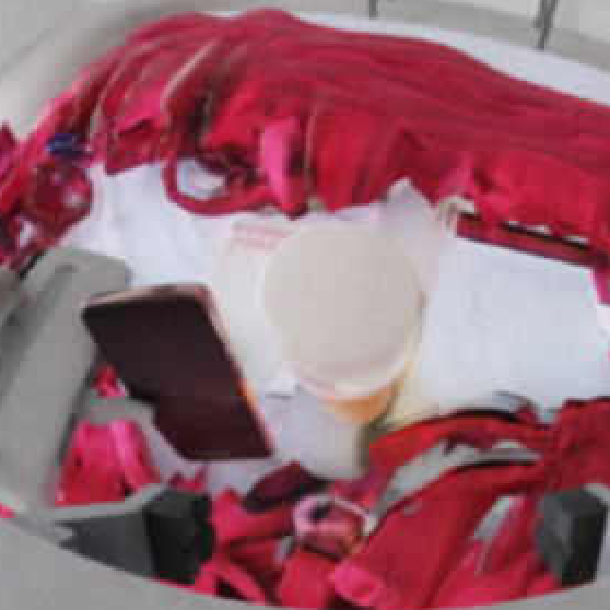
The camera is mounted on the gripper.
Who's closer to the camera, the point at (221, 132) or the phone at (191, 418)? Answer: The phone at (191, 418), by the look of it.
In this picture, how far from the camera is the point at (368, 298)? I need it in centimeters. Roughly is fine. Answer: 16 cm from the camera.
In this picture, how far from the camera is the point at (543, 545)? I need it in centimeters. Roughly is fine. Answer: I'd say 7 cm.
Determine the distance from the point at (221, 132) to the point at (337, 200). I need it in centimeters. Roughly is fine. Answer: That's roughly 18 cm.
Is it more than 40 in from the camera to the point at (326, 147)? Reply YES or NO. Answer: NO
